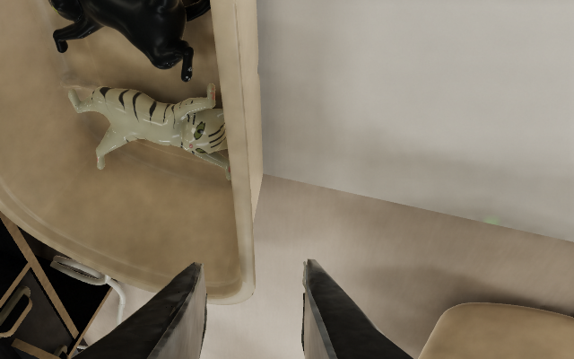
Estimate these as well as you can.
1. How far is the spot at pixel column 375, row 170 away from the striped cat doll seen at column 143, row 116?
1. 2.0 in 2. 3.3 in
2. 3.3 in
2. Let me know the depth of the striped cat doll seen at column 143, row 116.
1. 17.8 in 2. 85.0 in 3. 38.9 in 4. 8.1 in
4. 8.1 in
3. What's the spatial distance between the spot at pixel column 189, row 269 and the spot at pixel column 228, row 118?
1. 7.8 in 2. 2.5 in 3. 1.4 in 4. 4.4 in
3. 1.4 in
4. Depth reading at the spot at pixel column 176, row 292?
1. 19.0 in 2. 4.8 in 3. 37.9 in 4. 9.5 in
2. 4.8 in
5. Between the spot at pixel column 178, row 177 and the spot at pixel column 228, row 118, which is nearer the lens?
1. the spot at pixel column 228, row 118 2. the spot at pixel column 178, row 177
1. the spot at pixel column 228, row 118
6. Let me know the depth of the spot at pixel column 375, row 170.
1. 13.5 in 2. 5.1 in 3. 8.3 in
3. 8.3 in
